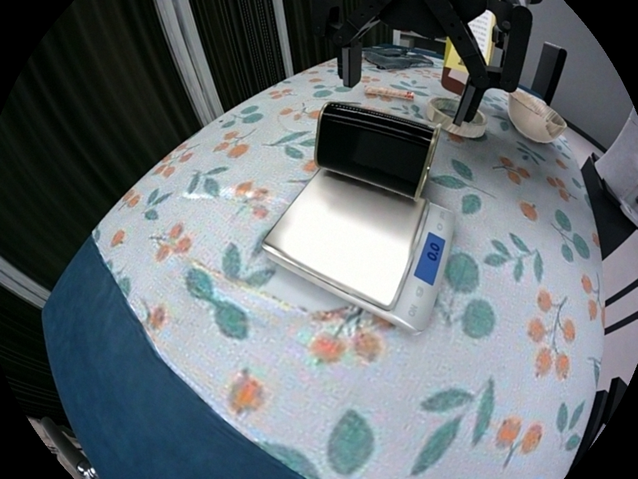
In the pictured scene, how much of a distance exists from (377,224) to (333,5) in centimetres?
16.9

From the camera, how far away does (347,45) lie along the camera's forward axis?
0.133m

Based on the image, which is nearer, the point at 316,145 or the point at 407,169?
the point at 407,169

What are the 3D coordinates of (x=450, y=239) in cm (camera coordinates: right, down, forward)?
(9.9, 0.0, 15.9)

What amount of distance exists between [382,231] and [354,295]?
0.051 meters

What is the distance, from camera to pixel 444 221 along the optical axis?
0.168 metres

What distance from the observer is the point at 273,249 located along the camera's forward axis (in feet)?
0.529

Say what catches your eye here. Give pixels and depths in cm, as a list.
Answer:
- digital scale [371,227]: 16.4 cm
- grey cloth [390,60]: 43.0 cm
- black rectangular tin [380,138]: 14.4 cm
- beige bowl [529,123]: 22.3 cm
- light wooden stick [382,91]: 32.4 cm

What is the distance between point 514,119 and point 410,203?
0.986 ft

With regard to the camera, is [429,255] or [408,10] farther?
[429,255]

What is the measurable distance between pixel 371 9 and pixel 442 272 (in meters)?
0.179

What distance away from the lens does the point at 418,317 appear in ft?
0.428

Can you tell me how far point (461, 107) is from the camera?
0.407 ft

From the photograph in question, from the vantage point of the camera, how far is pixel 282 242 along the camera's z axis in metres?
0.164

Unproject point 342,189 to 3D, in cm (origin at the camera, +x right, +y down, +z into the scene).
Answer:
(1.9, -4.0, 18.7)

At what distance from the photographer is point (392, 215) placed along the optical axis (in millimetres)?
169

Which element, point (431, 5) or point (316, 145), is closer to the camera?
point (431, 5)

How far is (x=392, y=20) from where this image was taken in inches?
3.84
